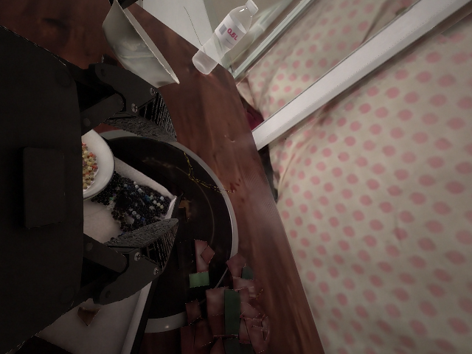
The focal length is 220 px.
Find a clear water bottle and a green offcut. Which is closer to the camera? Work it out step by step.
Clear water bottle: at (230, 29), depth ~ 59.2 cm
Green offcut: at (228, 310), depth ~ 33.2 cm
Depths: 33.2 < 59.2
Closer to the camera: green offcut
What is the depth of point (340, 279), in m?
0.572
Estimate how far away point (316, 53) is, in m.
0.685
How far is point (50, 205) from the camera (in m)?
0.062
